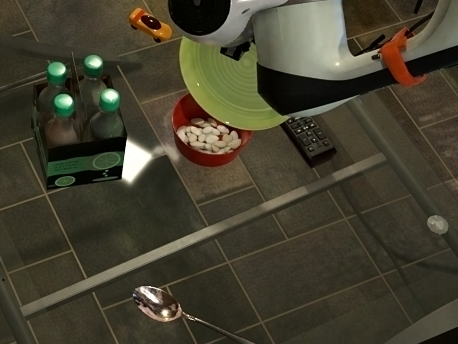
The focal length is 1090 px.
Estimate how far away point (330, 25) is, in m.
1.115
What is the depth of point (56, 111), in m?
1.422
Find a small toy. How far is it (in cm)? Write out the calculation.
Pixel: (146, 22)
Endpoints: (130, 15), (169, 37)
Size in the image = √((169 − 130)² + (37 − 15)²) = 45 px
Actual size ≈ 7.2 cm
Distance from the camera = focal length × actual size / size in the image = 1090 × 7.2 / 45 = 174.4 cm
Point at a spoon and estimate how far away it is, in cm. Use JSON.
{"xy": [167, 304], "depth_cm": 144.8}
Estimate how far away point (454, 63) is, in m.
1.051
